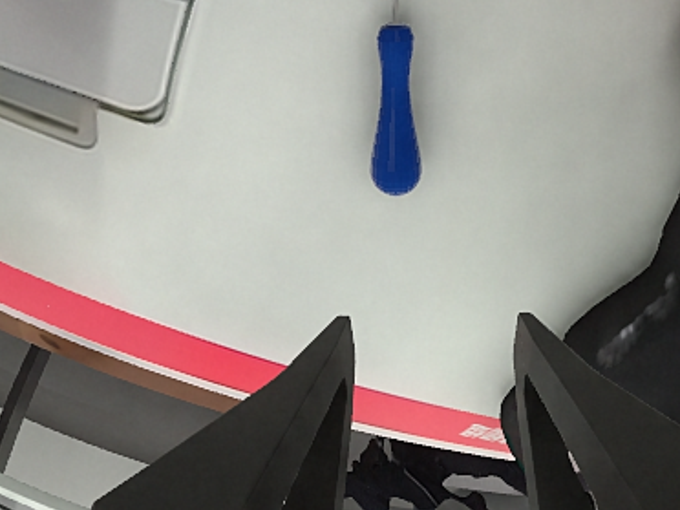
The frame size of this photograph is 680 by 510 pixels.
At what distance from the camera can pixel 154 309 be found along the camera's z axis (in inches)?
12.33

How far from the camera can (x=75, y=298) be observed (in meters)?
0.318

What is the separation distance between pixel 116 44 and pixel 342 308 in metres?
0.185

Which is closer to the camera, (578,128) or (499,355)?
(578,128)

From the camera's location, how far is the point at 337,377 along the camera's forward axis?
9.8 cm

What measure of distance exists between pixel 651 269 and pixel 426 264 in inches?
4.70

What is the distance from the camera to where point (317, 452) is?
0.330ft

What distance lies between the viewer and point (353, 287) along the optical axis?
0.899 ft

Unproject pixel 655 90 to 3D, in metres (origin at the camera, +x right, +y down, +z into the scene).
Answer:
(0.126, -0.068, 0.165)

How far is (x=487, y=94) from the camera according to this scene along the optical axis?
0.182 m

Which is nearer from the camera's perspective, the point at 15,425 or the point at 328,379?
the point at 328,379

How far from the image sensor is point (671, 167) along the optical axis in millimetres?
189

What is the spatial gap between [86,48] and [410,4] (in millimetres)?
136

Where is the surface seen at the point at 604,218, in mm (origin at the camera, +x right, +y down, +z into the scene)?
(127, -18, 217)

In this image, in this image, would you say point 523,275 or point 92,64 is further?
point 523,275

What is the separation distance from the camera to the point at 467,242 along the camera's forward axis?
0.240m

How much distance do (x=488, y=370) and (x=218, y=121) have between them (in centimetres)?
23.5
